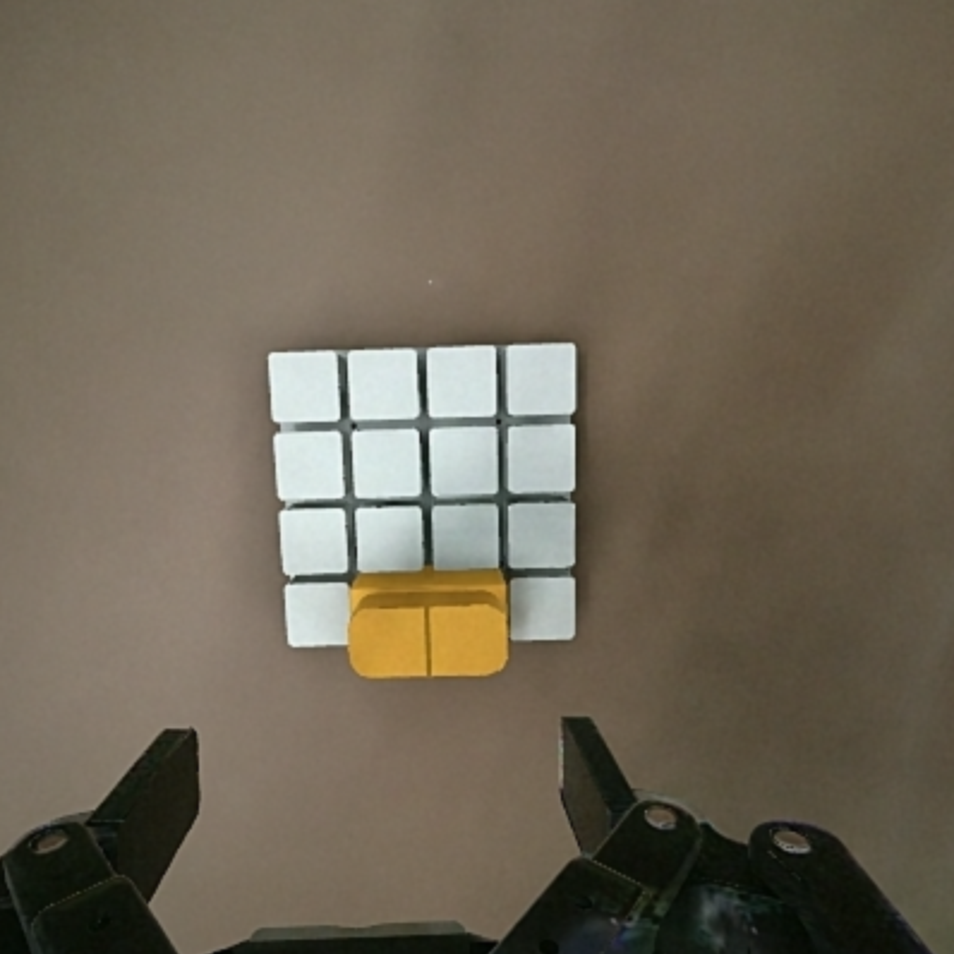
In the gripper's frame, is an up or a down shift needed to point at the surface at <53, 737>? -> down
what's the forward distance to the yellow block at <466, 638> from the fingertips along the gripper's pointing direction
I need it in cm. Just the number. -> 6.8
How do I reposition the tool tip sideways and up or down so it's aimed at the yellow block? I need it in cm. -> right by 2.5, up by 0.2
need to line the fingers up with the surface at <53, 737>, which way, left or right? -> left
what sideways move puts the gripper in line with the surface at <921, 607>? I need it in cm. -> right by 24.2
